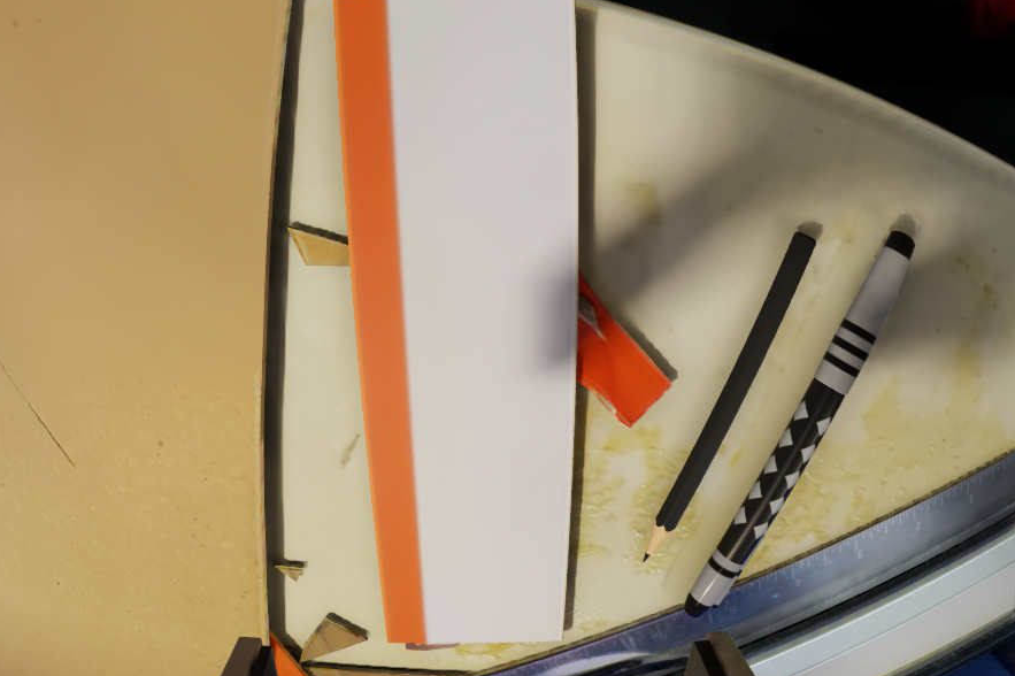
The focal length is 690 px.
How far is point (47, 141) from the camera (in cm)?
15.8
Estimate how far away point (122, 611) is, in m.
0.21
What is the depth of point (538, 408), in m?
0.19
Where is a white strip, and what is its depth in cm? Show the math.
Position in the image: (445, 277)
Edges: (355, 321), (578, 310)
Size in pixels = √((578 − 355)² + (321 − 310)²) = 223 px
True size ≈ 5.9 cm
Depth = focal length × true size ÷ size in pixels = 690 × 5.9 ÷ 223 = 18.3 cm
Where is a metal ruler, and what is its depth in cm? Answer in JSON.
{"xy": [835, 567], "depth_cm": 21.5}
